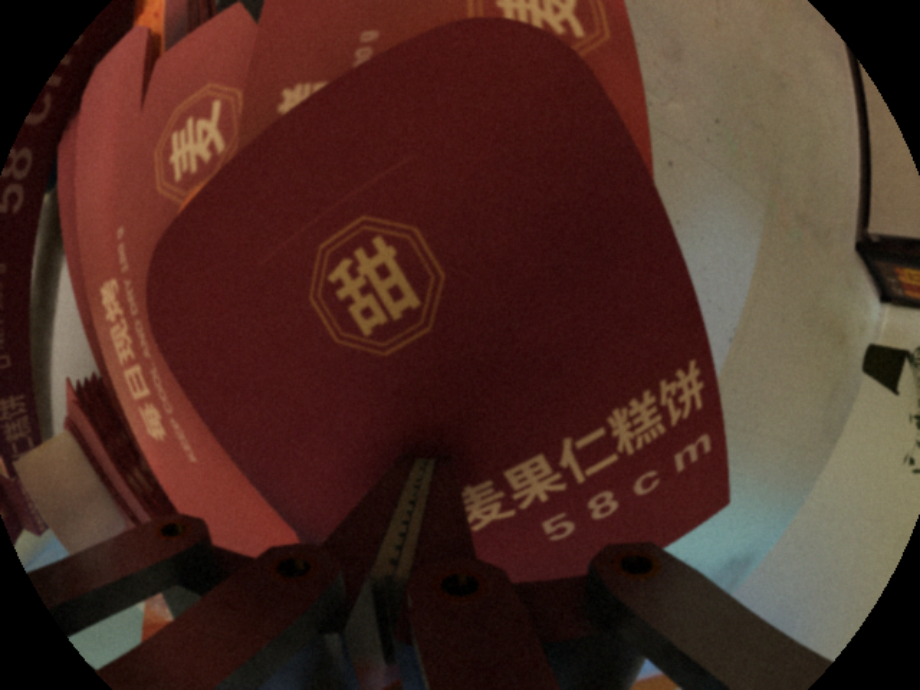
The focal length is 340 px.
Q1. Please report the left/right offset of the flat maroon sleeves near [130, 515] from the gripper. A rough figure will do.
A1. 19cm to the left.

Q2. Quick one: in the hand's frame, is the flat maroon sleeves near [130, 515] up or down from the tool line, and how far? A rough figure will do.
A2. 6cm down.

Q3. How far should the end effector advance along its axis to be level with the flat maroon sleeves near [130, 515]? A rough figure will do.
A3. 3cm.

